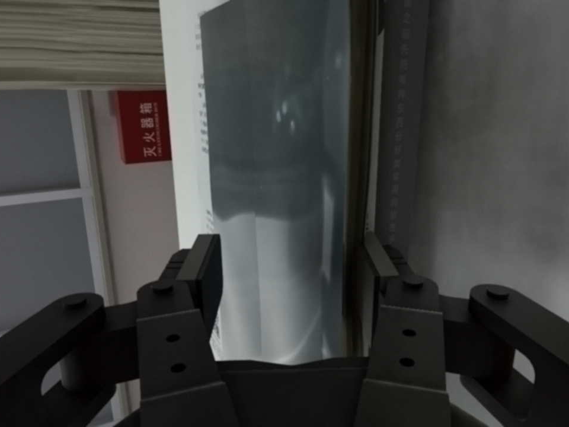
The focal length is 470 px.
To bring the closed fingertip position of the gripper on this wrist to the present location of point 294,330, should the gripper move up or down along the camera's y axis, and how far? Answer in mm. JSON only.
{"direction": "down", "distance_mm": 25}

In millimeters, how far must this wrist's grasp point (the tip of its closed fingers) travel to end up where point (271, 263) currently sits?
31

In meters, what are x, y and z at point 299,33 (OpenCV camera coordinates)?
(0.004, -0.052, 0.136)

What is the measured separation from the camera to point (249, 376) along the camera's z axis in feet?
0.273

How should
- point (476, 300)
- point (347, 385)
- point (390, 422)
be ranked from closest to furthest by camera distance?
point (390, 422), point (347, 385), point (476, 300)

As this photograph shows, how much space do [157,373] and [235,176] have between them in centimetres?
14.9

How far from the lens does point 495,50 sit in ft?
0.508

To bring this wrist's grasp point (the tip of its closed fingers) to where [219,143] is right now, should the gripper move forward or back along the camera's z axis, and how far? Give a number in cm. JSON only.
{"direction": "forward", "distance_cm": 8.0}

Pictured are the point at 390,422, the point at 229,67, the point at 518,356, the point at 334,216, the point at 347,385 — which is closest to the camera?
the point at 390,422

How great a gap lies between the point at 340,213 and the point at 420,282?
30 mm

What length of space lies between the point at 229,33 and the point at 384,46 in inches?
2.91

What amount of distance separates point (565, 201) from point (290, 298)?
93mm

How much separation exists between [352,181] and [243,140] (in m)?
0.082

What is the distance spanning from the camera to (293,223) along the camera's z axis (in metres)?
0.156

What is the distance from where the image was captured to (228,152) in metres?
0.223

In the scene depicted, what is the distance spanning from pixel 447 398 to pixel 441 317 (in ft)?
0.087

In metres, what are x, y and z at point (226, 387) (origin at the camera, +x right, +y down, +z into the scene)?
(-0.008, 0.025, 0.068)

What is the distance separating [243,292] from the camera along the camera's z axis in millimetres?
231

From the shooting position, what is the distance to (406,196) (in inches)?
7.00

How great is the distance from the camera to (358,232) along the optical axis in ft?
0.468

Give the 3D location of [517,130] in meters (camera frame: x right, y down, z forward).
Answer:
(0.076, -0.027, 0.152)

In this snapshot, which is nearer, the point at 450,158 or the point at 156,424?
the point at 156,424

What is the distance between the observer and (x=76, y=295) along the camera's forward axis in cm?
10.8

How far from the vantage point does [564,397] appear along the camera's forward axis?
0.277 feet

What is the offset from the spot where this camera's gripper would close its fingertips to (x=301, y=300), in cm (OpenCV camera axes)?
(0.5, 1.2, 0.2)

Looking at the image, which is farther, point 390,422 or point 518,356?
point 518,356

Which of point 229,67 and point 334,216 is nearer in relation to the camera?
point 334,216
